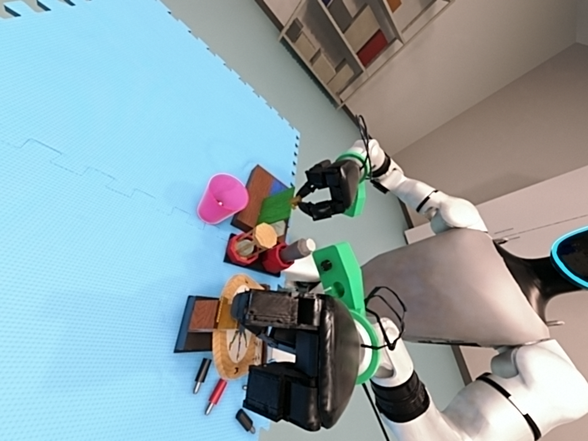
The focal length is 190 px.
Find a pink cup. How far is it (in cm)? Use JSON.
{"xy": [238, 200], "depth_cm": 38.1}
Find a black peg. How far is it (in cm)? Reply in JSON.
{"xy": [244, 416], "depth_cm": 28.6}
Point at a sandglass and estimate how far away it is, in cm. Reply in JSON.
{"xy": [264, 236], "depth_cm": 33.3}
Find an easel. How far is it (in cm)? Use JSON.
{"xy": [196, 326], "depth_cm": 18.8}
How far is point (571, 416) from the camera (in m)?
0.230
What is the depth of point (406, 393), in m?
0.228
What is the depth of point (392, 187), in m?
0.510
